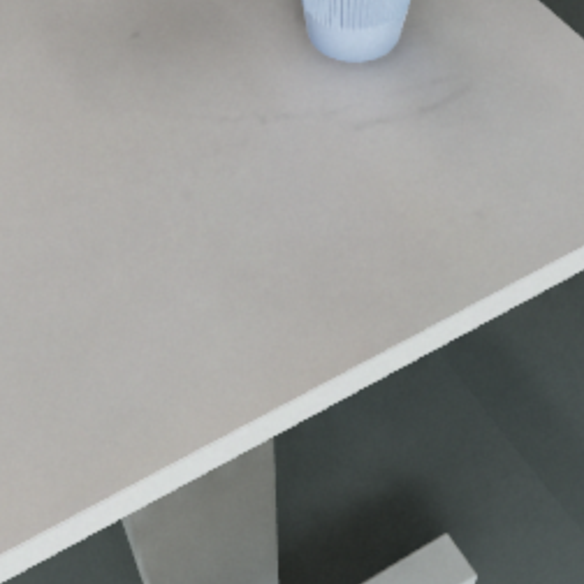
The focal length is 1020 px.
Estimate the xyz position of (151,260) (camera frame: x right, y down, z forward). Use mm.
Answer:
(-70, -16, 509)

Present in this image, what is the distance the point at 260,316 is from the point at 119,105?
0.539ft

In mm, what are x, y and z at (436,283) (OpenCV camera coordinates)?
(71, -4, 501)

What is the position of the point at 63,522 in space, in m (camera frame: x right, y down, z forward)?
(-0.096, 0.097, 0.432)

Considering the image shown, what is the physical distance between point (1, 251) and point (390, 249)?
196 mm

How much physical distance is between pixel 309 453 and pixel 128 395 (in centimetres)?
82.0

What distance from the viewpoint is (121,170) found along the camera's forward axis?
54.3cm

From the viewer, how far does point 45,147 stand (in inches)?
21.77

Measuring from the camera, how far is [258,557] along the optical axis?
0.765 meters

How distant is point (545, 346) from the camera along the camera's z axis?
53.28 inches

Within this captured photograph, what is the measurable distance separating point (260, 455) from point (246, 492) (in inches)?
1.71

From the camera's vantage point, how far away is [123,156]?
549 mm

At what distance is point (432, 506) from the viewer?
1.228 m

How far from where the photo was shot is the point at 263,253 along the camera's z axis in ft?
1.679

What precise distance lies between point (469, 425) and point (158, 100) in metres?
0.822

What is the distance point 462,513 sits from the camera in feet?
4.013

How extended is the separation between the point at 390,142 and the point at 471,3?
0.129m

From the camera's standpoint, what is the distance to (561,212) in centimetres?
52.7
